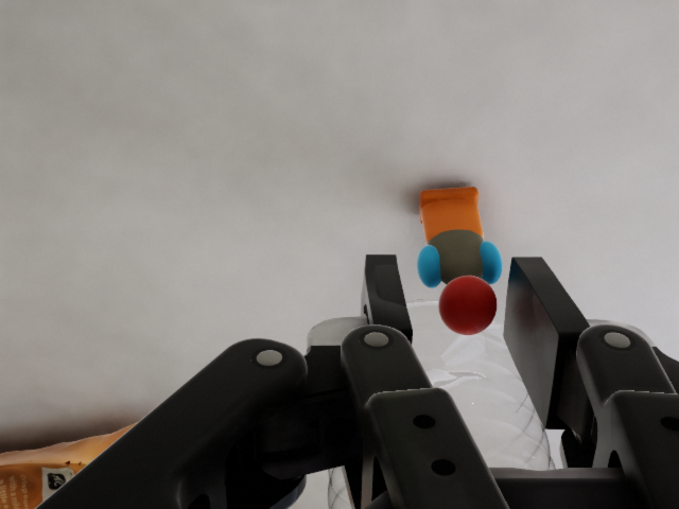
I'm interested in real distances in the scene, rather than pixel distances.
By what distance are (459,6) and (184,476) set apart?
113 millimetres

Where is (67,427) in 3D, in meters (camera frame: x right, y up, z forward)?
(-0.098, -0.062, 0.262)

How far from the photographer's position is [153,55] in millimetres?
164

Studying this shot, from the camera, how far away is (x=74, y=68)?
165 mm

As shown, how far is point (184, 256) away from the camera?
0.674 ft

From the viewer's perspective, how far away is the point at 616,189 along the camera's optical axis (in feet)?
0.628

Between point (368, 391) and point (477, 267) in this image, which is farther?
point (477, 267)

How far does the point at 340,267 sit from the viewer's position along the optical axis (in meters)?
0.209

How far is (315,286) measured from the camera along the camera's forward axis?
214mm

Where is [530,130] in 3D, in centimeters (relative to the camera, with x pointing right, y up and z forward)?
(4.7, 3.0, 17.9)

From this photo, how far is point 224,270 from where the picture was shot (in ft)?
0.687

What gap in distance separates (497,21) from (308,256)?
0.082m

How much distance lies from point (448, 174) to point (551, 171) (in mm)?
26

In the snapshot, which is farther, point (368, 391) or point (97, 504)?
point (368, 391)

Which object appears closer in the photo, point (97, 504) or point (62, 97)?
point (97, 504)

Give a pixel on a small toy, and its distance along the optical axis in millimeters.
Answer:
(468, 315), 160 millimeters

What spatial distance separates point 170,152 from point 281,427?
0.091m

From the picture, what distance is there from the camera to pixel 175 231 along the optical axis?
0.199 m
